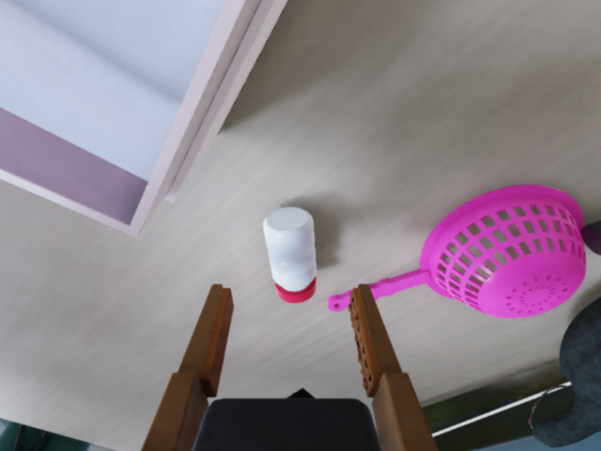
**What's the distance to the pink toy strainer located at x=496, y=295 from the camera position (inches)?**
about 5.0 inches

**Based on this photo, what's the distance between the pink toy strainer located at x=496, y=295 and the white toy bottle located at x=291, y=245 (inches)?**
about 3.6 inches

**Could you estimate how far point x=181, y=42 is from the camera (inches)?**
about 3.5 inches

